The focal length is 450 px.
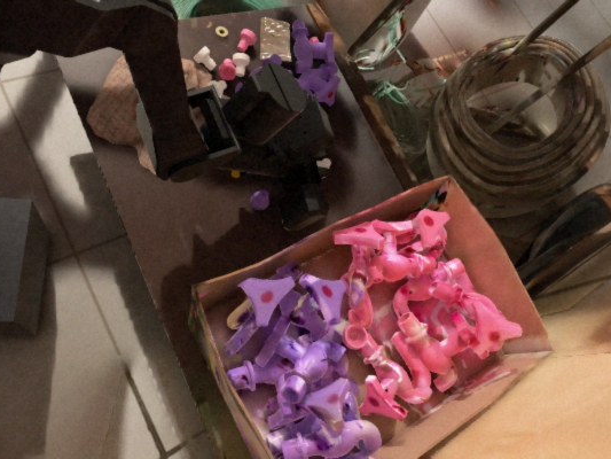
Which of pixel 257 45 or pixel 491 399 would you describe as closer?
pixel 491 399

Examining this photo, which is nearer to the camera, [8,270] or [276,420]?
[276,420]

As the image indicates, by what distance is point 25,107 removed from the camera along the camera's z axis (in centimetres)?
66.0

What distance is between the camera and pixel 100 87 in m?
0.576

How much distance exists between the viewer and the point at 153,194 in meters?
0.553

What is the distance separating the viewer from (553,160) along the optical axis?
0.801 meters

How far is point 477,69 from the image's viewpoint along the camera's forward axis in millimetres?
847

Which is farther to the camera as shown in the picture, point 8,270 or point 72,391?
point 72,391

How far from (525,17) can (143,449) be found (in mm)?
1288

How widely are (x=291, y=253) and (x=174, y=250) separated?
0.166 m

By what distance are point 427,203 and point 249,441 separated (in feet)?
1.113

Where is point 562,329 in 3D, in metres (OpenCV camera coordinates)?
(0.294, 0.115, 0.529)

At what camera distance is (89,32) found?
0.717ft

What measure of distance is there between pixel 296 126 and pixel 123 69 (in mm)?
267

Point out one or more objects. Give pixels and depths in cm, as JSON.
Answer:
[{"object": "hose coil", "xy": [519, 183], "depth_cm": 79.9}, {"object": "pink tap", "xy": [383, 264], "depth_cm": 45.5}, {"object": "purple tap", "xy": [299, 386], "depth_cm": 37.4}]

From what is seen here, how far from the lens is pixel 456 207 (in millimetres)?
525

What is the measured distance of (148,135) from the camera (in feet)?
1.300

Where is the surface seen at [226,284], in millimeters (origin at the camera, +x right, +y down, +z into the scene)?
(-73, 50, 409)
